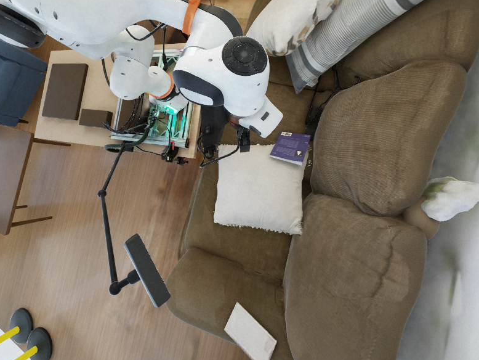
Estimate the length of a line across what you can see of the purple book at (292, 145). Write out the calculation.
True span ~ 15.2 cm
Opposite edges: (276, 141), (306, 150)
Apparent span = sqrt((306 - 276)**2 + (150 - 141)**2) = 31 px
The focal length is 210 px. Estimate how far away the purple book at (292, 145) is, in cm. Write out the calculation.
Distance from the camera = focal length * true span / apparent span = 210 * 15.2 / 31 = 103.0 cm
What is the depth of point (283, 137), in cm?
110.7
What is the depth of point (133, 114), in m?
1.09
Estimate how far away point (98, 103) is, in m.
1.25
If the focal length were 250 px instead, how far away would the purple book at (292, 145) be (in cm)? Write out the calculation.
Distance from the camera = focal length * true span / apparent span = 250 * 15.2 / 31 = 122.6 cm
